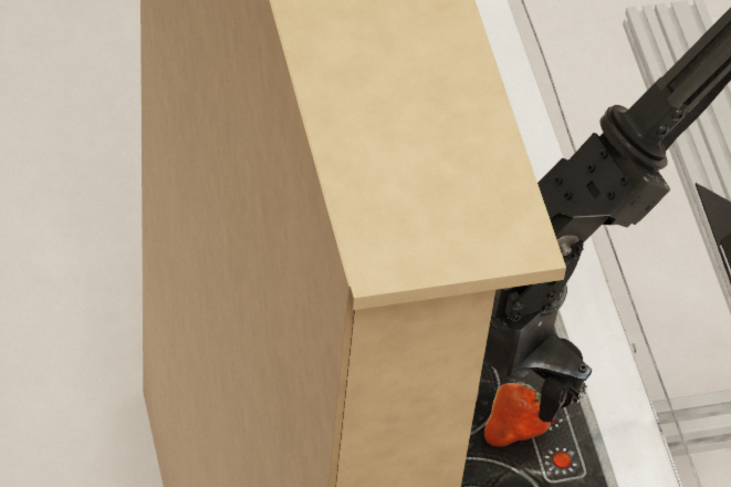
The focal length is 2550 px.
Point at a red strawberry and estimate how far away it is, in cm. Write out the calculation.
Pixel: (510, 423)
Endpoints: (502, 385), (521, 440)
Span in pixels = √((521 - 502)² + (440 - 385)²) = 58 px
Actual span ≈ 3.9 cm
Depth = focal length × actual span / span in pixels = 2550 × 3.9 / 58 = 171.5 cm
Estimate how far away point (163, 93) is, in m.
1.876
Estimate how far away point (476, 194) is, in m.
1.292
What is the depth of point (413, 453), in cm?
139.2
